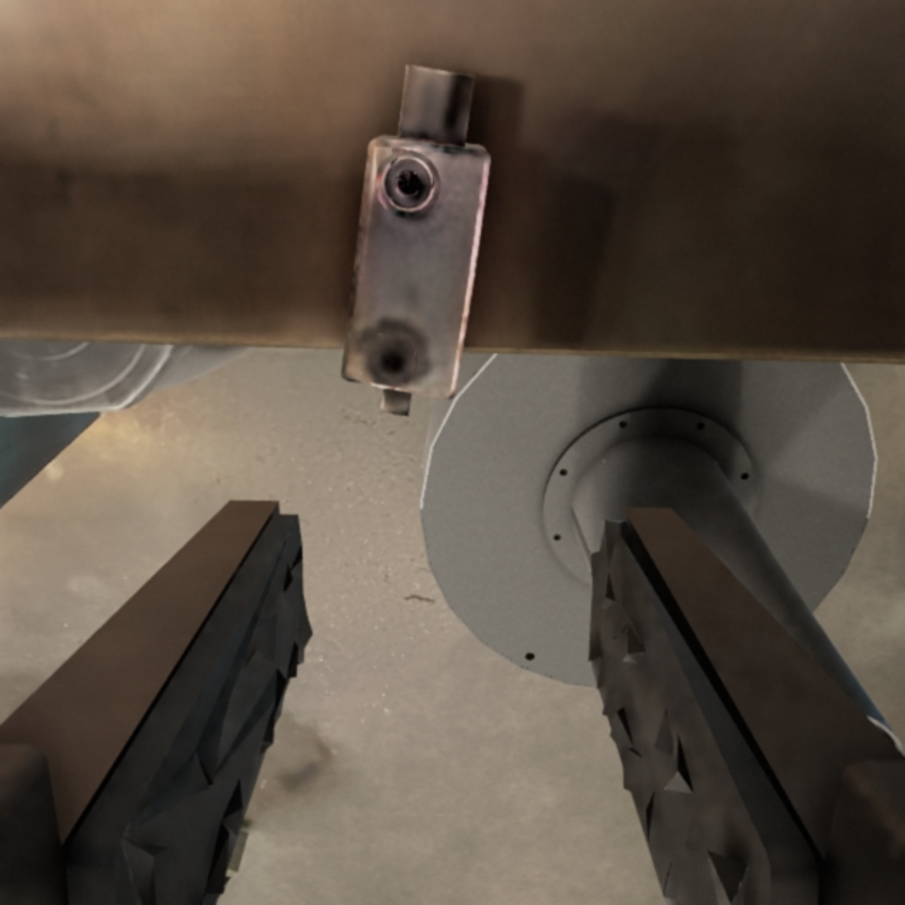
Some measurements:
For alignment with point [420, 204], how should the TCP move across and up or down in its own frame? left: 0.5 centimeters / up: 3.5 centimeters
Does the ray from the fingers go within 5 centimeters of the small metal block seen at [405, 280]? yes
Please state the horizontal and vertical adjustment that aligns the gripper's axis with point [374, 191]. left: 1.2 centimeters / up: 3.6 centimeters
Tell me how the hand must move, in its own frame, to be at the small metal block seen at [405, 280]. left: 0.8 centimeters / up: 2.3 centimeters / forward: 6.0 centimeters
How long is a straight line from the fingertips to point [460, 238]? 6.6 centimeters
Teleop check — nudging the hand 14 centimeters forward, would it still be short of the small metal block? no
